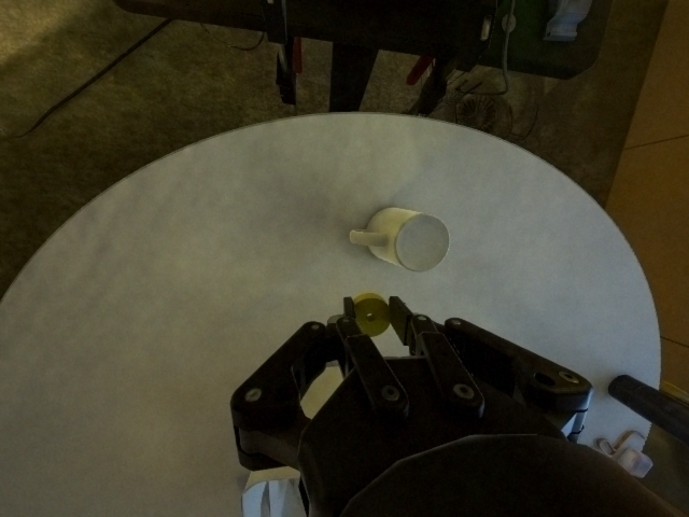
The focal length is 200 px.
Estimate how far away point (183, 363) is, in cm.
33.1
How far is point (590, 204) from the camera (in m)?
0.340
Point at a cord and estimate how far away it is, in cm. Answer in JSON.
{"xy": [472, 93], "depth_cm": 34.2}
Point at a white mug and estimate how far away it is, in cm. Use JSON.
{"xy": [406, 236], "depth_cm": 21.5}
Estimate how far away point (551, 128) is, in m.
1.021
